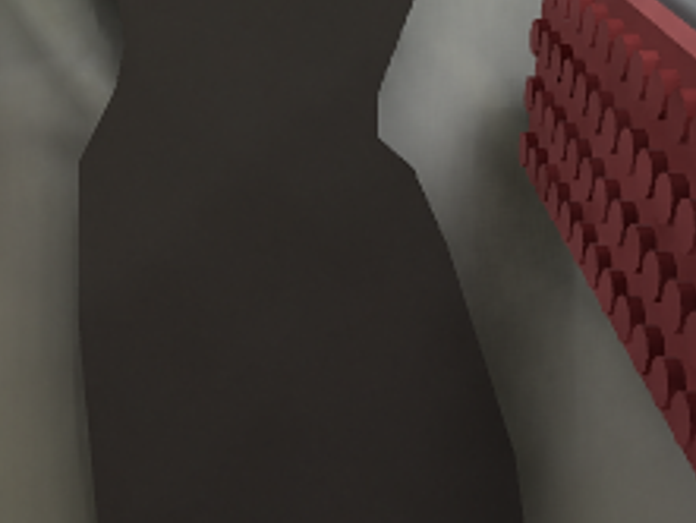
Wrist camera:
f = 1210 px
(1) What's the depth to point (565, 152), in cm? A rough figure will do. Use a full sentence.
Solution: The distance from the camera to point (565, 152) is 10 cm.
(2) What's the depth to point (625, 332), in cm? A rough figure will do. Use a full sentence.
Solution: The distance from the camera to point (625, 332) is 8 cm.
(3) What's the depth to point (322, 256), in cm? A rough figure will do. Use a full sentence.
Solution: The distance from the camera to point (322, 256) is 11 cm.
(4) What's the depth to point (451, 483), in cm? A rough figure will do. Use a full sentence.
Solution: The distance from the camera to point (451, 483) is 11 cm.
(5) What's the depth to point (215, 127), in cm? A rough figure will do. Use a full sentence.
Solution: The distance from the camera to point (215, 127) is 11 cm.
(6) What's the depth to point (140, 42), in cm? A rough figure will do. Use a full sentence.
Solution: The distance from the camera to point (140, 42) is 11 cm.
